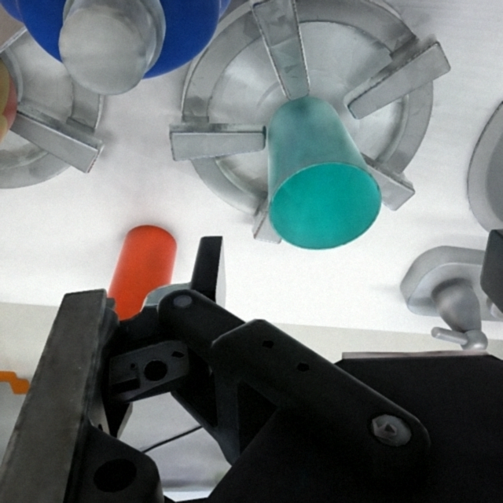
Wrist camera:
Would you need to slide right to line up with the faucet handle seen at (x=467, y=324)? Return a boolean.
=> True
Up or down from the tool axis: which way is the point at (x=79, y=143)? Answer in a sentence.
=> In gripper coordinates, pointing straight at the point at (x=79, y=143) requires the gripper to move up.
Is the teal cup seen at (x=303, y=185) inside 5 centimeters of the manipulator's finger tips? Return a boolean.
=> False
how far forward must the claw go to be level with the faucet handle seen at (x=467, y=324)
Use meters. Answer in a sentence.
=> Depth-wise, along the approach, the faucet handle seen at (x=467, y=324) lies in front of the fingers by 0.108 meters.
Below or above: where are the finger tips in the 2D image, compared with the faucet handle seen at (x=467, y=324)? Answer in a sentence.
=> The finger tips appear above the faucet handle seen at (x=467, y=324) in the 2D image.
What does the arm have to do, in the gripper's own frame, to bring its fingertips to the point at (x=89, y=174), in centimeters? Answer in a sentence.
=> In the end effector's own frame, reaching the point at (x=89, y=174) takes a move of 12.7 centimeters to the left, 1.1 centimeters down and 11.4 centimeters forward.
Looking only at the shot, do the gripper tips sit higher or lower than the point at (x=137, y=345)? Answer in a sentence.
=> The gripper tips are higher in the shot.
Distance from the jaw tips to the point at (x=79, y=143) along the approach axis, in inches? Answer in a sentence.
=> The along-axis distance from the fingertips to the point at (x=79, y=143) works out to 3.1 inches.
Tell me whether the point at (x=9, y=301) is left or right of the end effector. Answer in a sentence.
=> The side of the gripper that the point at (x=9, y=301) is on is the left.
